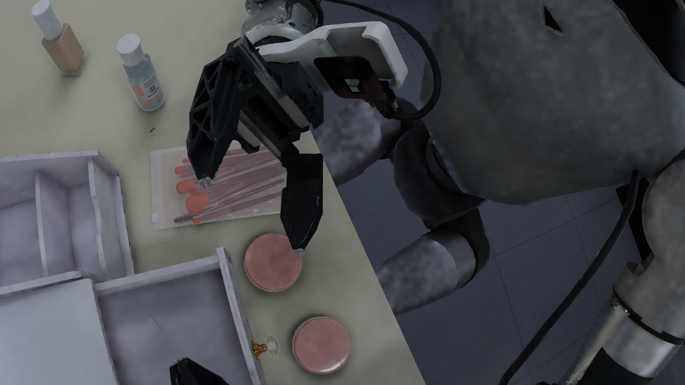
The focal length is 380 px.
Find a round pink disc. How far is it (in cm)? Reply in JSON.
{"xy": [282, 271], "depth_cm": 34.7}
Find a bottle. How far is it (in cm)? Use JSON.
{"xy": [67, 51], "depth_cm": 31.2}
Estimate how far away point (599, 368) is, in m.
0.20
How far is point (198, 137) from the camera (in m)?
0.17
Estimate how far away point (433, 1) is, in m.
1.57
